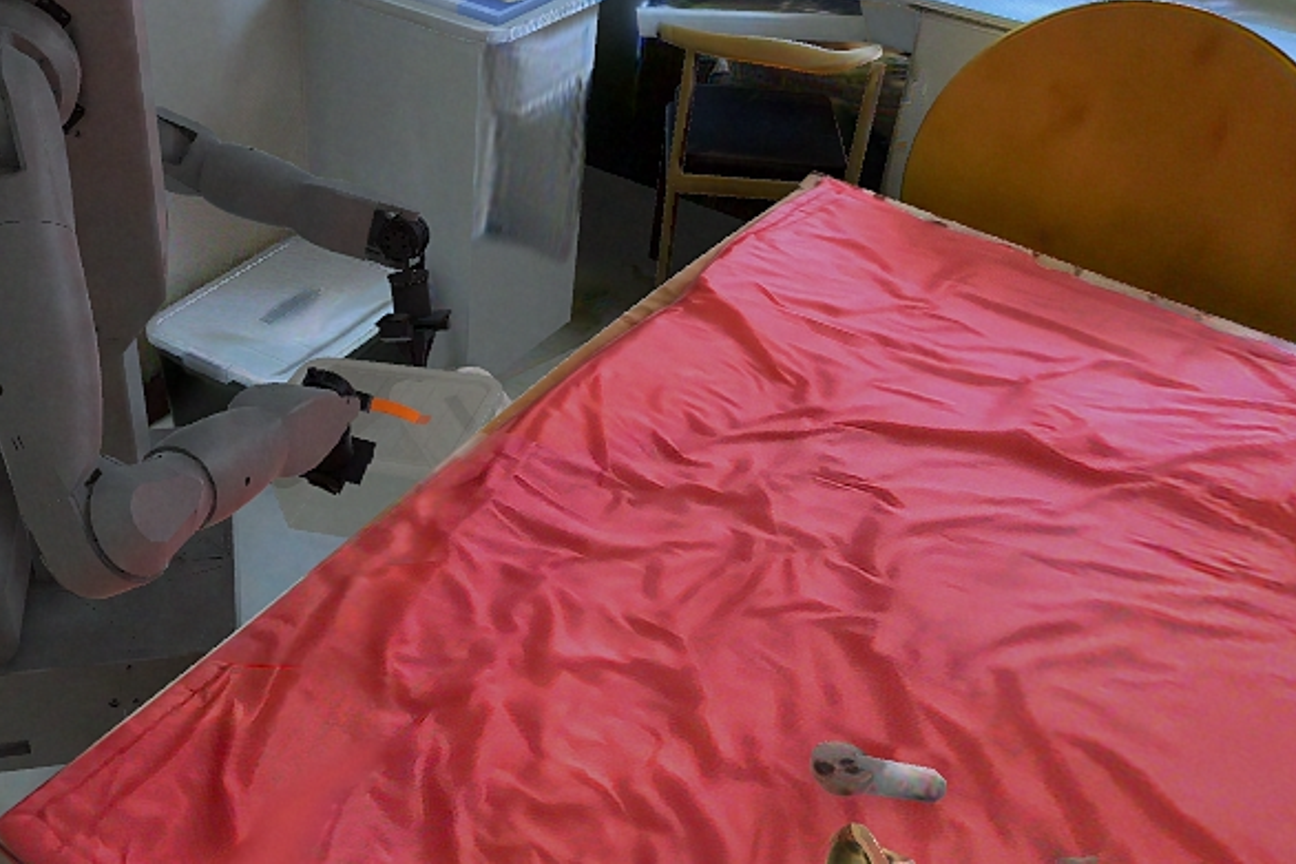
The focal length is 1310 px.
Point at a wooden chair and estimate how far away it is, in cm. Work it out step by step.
Position in the image: (706, 116)
Edge pixels: (661, 155), (862, 161)
Span in the image = sqrt((862 - 661)**2 + (161 - 155)**2) = 201 px
Physical span ~ 41.2 cm
Depth = focal length * physical span / span in the image = 1310 * 41.2 / 201 = 268.5 cm
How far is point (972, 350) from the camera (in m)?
1.963
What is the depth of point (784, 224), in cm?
224.0
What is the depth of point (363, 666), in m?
1.369
